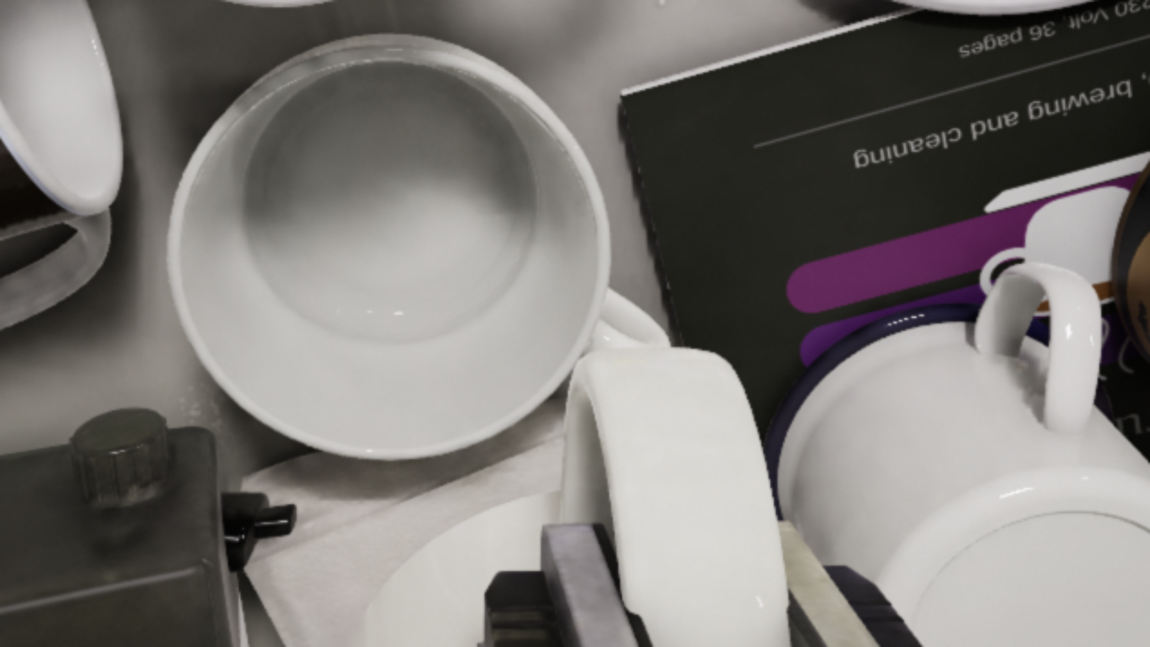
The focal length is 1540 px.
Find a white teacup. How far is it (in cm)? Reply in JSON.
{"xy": [402, 311], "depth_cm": 39.6}
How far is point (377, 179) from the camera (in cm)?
38.4
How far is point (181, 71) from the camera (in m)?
0.38
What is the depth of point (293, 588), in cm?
39.6
